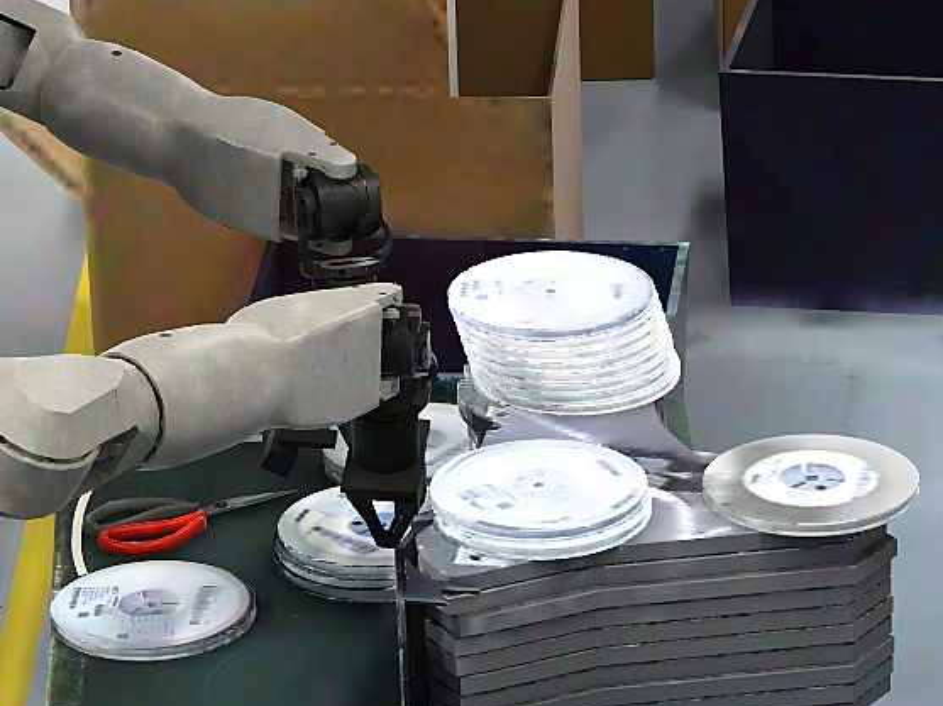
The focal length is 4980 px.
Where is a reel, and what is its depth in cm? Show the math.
Pixel: (788, 495)
Opposite edges: (703, 485), (919, 485)
Size in the image = 919 - 703 = 216 px
Actual size ≈ 17.7 cm
Depth = focal length × actual size / size in the image = 4980 × 17.7 / 216 = 408.1 cm
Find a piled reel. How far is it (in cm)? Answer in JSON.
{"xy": [596, 544], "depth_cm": 400.2}
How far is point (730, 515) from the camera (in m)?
4.05
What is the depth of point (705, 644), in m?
4.06
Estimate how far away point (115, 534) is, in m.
4.45
